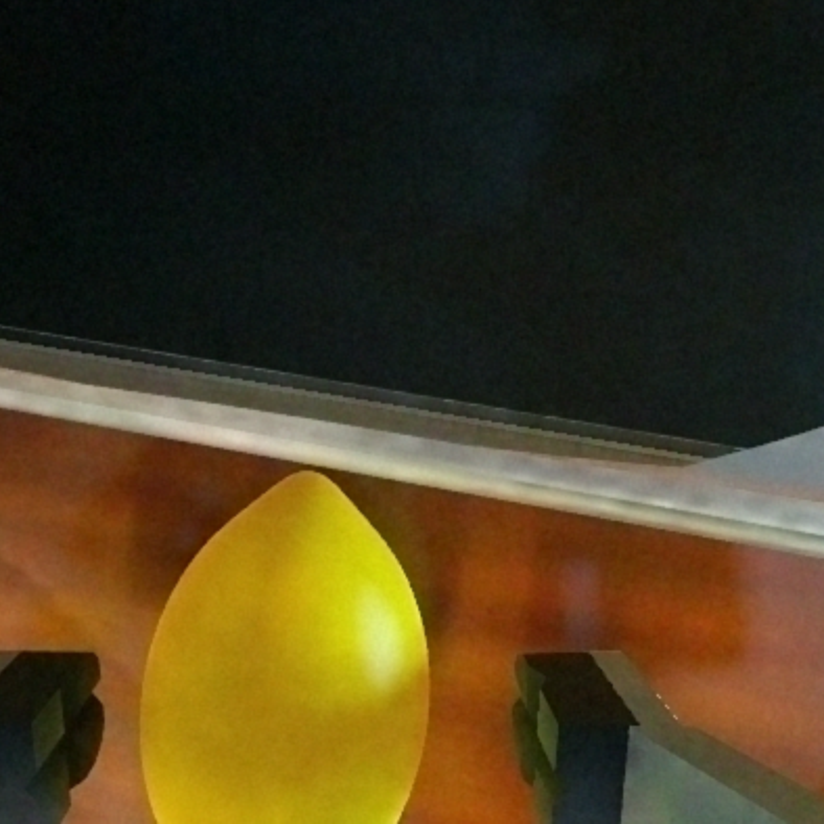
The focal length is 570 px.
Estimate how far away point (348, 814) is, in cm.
6.5
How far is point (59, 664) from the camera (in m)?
0.078
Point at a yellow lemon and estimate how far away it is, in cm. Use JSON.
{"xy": [281, 733], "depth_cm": 6.4}
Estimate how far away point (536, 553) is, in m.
0.099
